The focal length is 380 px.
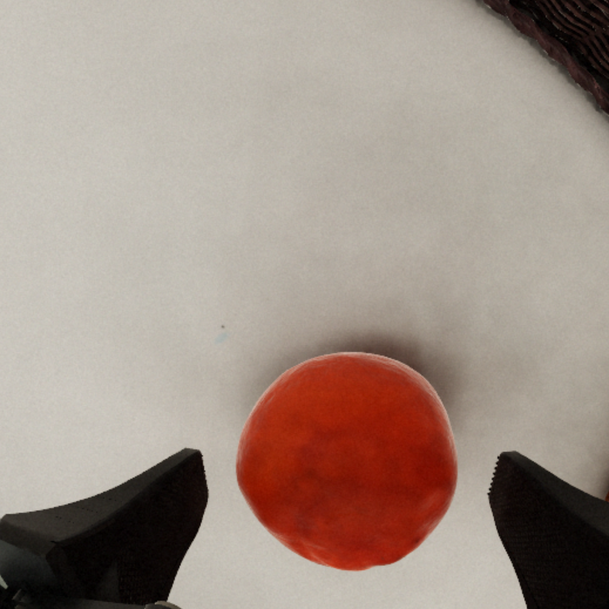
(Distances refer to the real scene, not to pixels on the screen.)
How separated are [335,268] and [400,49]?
0.090m

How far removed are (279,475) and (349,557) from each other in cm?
3.5

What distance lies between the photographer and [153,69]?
0.432ft

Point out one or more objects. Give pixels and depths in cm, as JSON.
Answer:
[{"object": "orange red persimmon", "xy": [352, 480], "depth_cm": 8.5}]

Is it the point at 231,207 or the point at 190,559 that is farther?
the point at 190,559

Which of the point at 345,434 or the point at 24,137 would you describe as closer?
the point at 345,434

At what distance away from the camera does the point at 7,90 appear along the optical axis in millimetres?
140

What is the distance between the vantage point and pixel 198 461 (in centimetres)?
11.2

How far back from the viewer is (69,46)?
0.133m

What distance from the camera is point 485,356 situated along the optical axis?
13.4 centimetres

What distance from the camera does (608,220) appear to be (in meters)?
0.119

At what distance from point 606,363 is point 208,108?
0.649 ft

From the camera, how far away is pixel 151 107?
0.441 ft

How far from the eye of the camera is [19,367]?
0.162m

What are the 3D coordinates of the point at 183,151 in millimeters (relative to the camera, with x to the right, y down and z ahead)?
(-48, -60, 136)

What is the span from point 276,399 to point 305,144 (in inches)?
3.53

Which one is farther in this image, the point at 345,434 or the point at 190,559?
the point at 190,559

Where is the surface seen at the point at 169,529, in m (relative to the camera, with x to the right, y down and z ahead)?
(-0.039, 0.062, 0.088)
